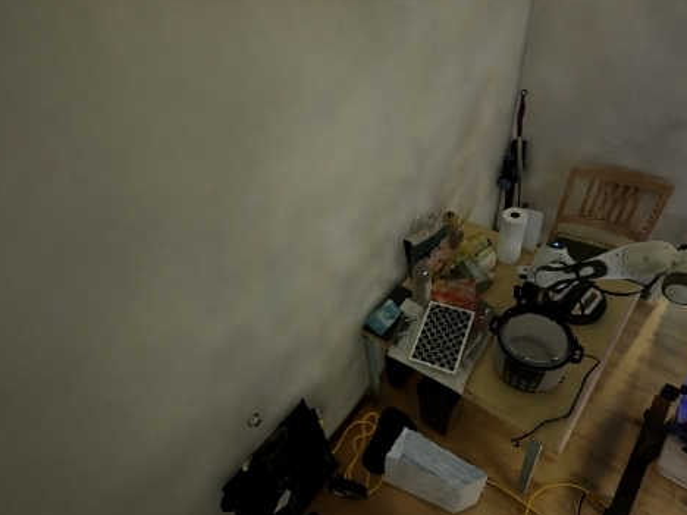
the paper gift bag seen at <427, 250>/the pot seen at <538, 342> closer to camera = pot
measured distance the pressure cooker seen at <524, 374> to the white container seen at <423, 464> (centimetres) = 96
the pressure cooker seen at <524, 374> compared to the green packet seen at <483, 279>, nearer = pressure cooker
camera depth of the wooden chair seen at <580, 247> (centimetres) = 248
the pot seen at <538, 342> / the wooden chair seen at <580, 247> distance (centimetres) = 105
